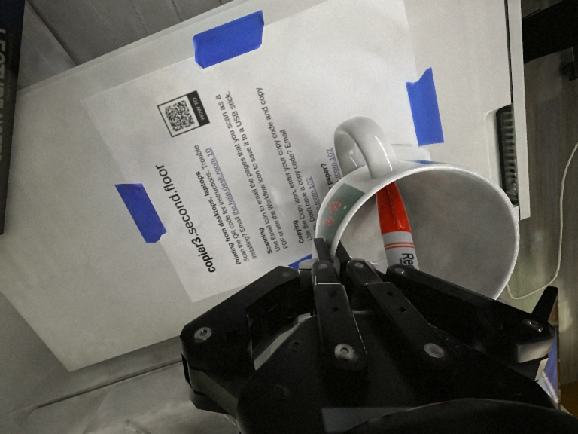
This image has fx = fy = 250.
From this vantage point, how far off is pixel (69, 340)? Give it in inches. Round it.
approximately 11 in
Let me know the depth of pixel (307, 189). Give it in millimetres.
approximately 244 mm
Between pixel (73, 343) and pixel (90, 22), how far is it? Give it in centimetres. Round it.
approximately 35 cm
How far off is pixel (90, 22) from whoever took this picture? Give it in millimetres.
approximately 258 mm
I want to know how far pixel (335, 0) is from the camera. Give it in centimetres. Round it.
approximately 20 cm
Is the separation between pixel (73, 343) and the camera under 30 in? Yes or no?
yes
